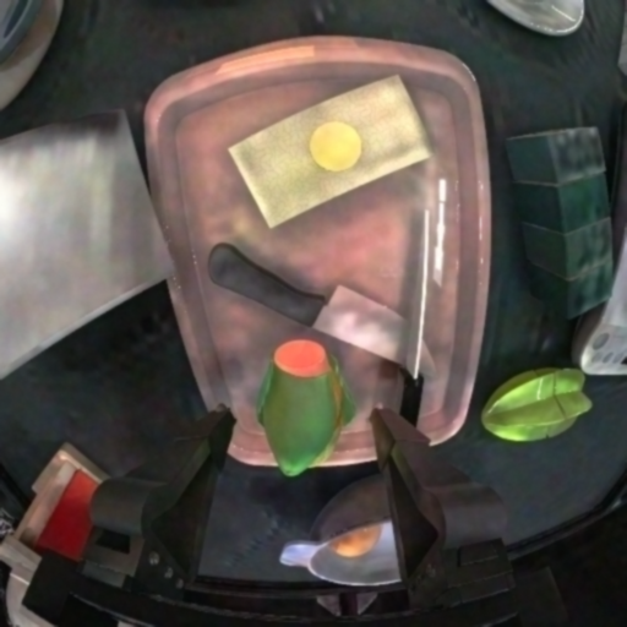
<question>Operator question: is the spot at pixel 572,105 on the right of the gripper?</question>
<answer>Yes</answer>
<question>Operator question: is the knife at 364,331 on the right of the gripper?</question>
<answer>Yes</answer>
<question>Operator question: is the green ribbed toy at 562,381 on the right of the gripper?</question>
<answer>Yes</answer>
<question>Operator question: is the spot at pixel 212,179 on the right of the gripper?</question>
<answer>No</answer>
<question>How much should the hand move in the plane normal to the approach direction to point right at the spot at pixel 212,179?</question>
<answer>Left: 3.9 cm / up: 10.3 cm</answer>
